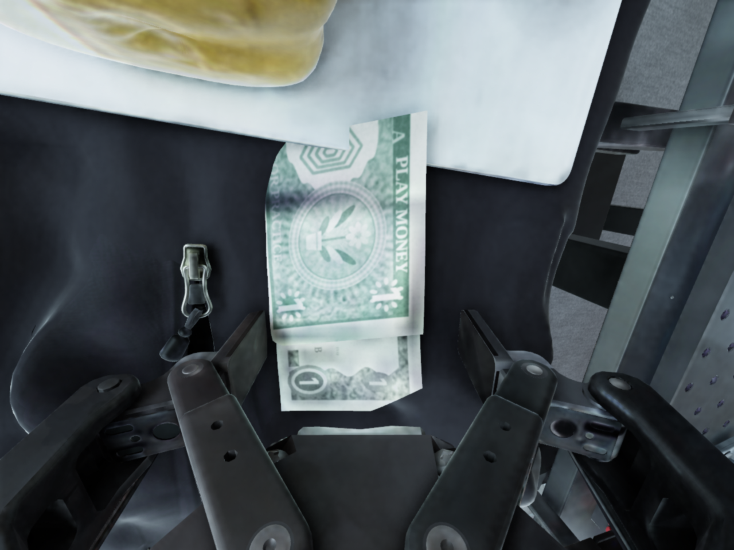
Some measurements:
Camera-to-dollar bills seen at <315, 256> range?
11.6cm
the depth at the spot at pixel <106, 126>?
8.8cm
What's the camera's distance to the spot at pixel <439, 282>?
13.4cm
Please report the distance between the lens and the spot at pixel <128, 56>.
6.9cm
Hey, which is nearer the camera, the spot at pixel <295, 22> or the spot at pixel <339, 142>?
the spot at pixel <295, 22>
Camera distance of the spot at pixel <226, 262>?
11.3cm
distance from the spot at pixel <226, 262> to the dollar bills seen at <315, 256>?
3.4cm
